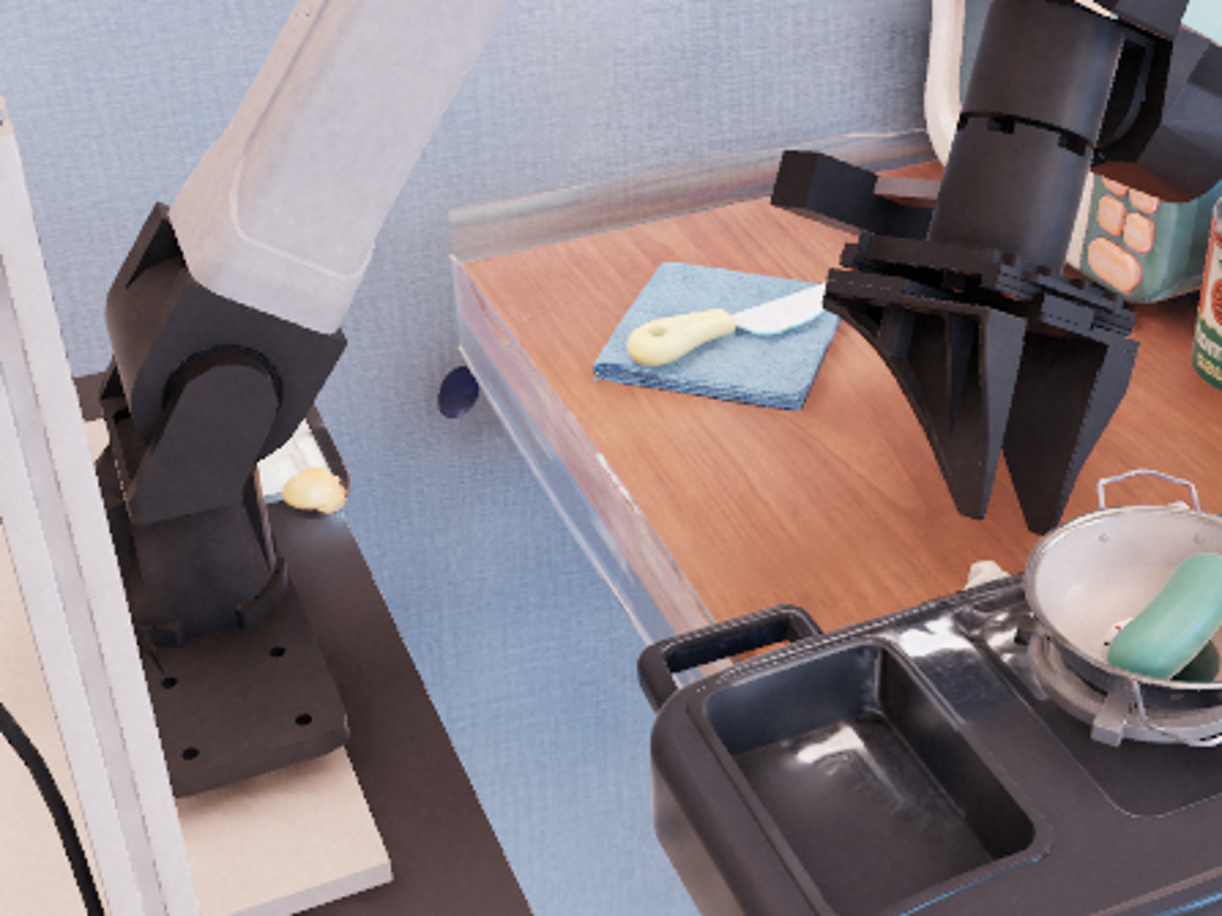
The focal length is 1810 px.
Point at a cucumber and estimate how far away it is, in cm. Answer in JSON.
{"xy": [1157, 624], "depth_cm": 60.3}
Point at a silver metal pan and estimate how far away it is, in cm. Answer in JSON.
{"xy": [1111, 575], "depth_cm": 65.6}
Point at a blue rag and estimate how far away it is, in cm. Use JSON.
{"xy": [742, 373], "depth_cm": 86.2}
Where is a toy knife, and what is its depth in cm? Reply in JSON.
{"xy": [679, 337], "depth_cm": 86.7}
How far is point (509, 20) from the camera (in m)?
1.014
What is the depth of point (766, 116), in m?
1.078
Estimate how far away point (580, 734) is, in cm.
131.2
